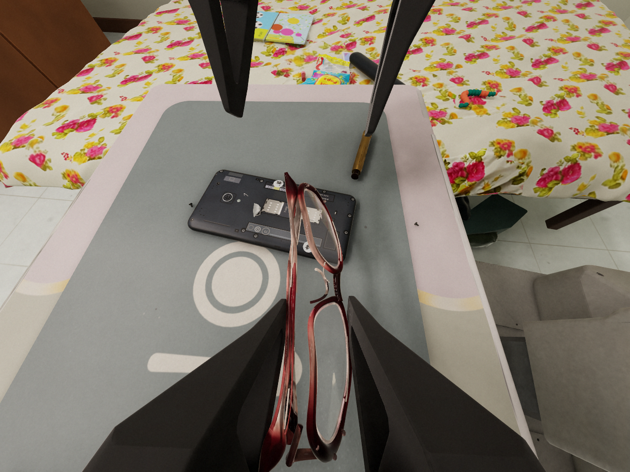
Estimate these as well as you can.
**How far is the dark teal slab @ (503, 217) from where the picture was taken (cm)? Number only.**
77.7

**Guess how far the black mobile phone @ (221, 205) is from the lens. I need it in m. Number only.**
0.200

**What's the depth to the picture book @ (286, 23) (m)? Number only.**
0.816

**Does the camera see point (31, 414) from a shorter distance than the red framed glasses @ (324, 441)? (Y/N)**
N

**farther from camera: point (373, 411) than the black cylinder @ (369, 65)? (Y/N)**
N

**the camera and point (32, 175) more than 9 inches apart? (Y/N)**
Y

